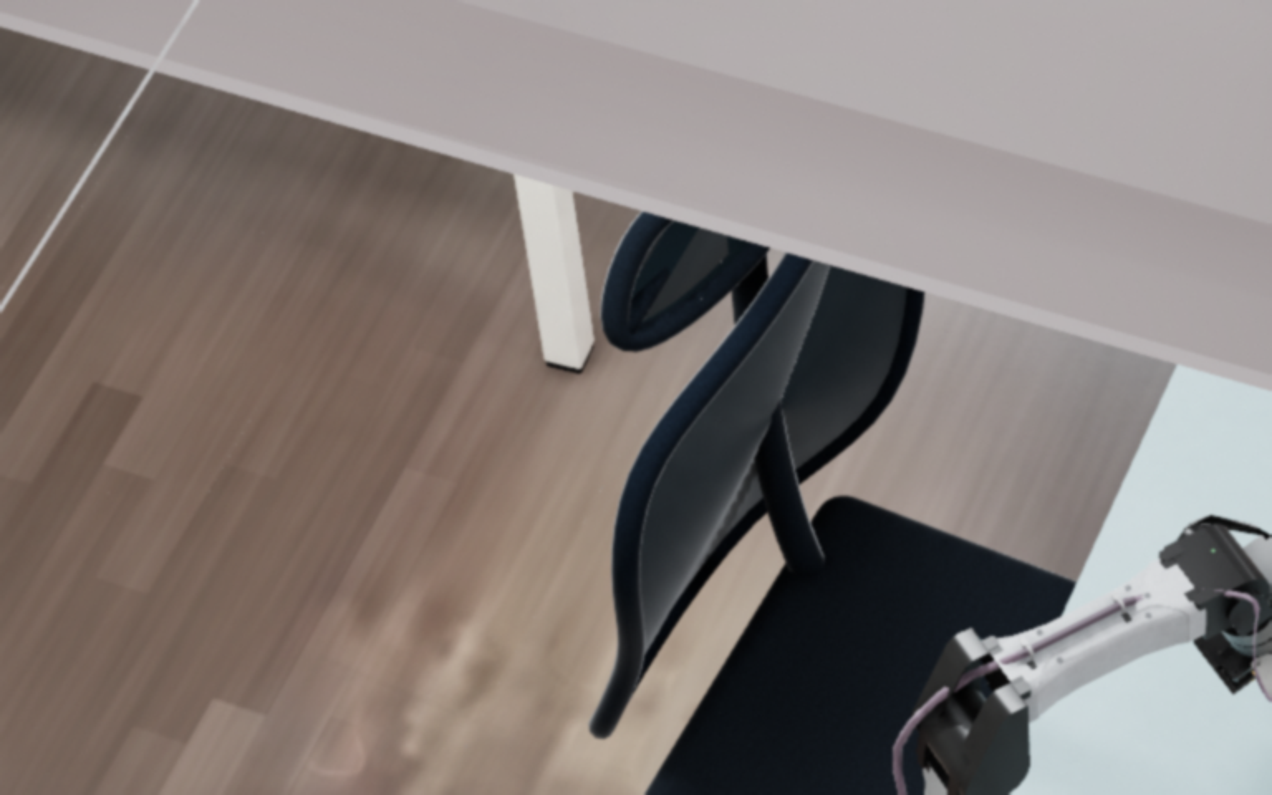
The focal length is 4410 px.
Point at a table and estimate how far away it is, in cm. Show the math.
Position in the image: (545, 212)
Endpoints: (531, 276), (582, 268)
Size in the image = √((582 - 531)² + (276 - 268)²) = 52 px
Real size ≈ 6.4 cm
Depth = focal length × real size / size in the image = 4410 × 6.4 / 52 = 542.8 cm
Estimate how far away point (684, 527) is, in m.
4.290
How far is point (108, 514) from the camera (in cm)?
532.1
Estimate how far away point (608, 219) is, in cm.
553.7
